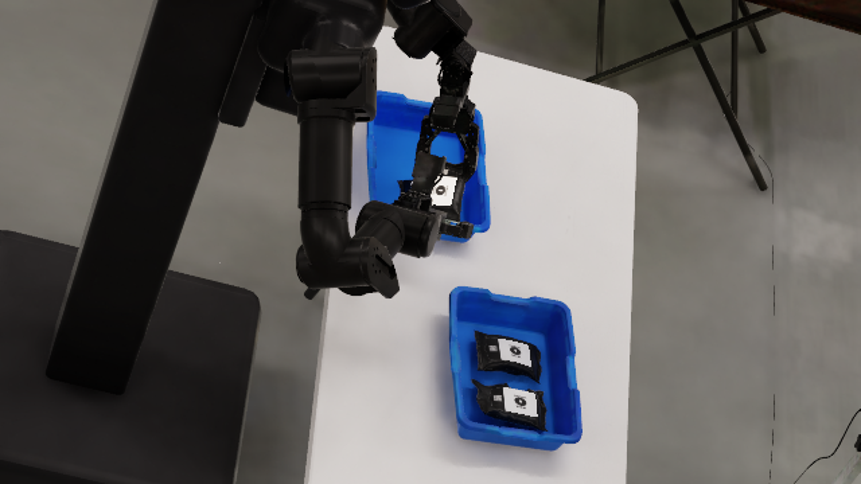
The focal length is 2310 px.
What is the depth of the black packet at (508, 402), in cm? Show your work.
Physical span ~ 6.7 cm
Endpoints: (505, 422), (512, 388)
Span in the image = sqrt((512 - 505)**2 + (422 - 388)**2) = 35 px
Depth = focal length * physical span / span in the image = 2310 * 6.7 / 35 = 442.2 cm
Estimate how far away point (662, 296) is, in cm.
560.3
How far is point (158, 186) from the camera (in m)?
4.149
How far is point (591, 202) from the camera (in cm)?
466.2
